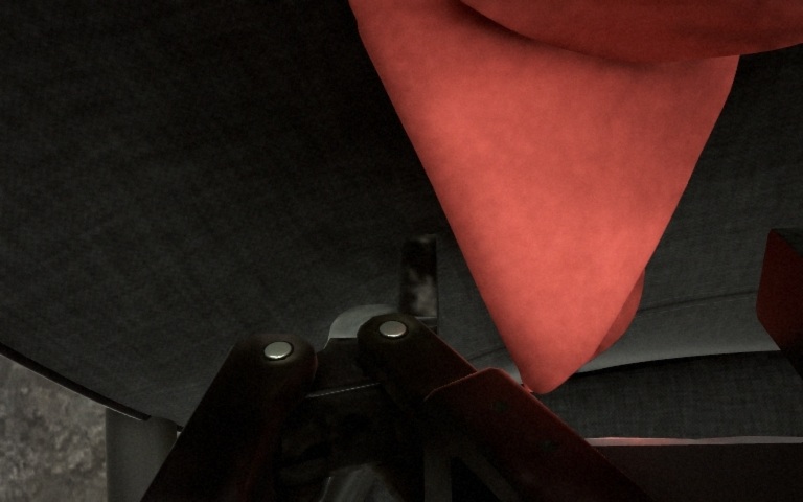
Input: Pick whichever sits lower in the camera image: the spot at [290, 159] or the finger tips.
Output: The finger tips are lower in the camera image.
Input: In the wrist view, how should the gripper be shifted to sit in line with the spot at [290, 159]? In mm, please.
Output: About 72 millimeters to the left and 15 millimeters up.
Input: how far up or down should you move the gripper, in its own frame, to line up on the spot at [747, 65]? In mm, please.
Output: The up/down move of the end effector in its own frame that lines it up with the spot at [747, 65] is 41 millimeters up.
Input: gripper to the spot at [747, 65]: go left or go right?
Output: Right, judging by the image.
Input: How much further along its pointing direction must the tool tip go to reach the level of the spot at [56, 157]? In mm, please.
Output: It's 5 millimeters.
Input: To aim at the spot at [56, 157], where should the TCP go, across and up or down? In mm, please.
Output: 123 millimeters to the left and 19 millimeters up.
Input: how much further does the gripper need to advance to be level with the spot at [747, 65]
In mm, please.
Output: That'd be 10 millimeters.
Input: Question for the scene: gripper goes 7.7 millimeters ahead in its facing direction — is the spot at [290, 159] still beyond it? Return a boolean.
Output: True
